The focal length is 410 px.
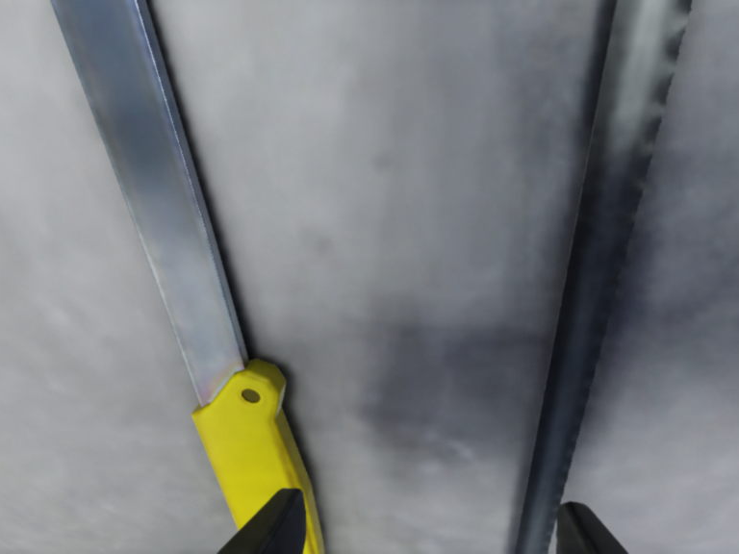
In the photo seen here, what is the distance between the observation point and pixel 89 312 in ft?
0.386

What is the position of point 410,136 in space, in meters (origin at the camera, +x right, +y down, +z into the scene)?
(0.008, -0.028, 0.080)

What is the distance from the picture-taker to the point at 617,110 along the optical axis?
2.51 inches

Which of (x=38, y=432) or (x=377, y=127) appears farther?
(x=38, y=432)

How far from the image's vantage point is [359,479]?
0.141 m

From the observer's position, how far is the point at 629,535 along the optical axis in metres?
0.136

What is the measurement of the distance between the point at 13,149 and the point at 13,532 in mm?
196

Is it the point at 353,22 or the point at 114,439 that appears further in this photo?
the point at 114,439

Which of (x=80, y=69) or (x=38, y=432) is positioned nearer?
(x=80, y=69)

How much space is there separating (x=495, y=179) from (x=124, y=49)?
7.2cm

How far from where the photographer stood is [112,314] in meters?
0.117

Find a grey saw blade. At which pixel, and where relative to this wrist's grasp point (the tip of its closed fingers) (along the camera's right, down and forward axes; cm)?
[591, 277], offset (3.2, -5.2, -1.0)

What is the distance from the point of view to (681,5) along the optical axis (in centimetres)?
5.6

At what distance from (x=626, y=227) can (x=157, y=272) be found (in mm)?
103

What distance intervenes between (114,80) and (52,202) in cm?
3.9

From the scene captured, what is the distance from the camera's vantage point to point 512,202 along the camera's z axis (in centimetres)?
8.3

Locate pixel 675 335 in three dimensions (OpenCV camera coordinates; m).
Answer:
(0.074, 0.014, 0.093)

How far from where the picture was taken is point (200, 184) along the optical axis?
92mm
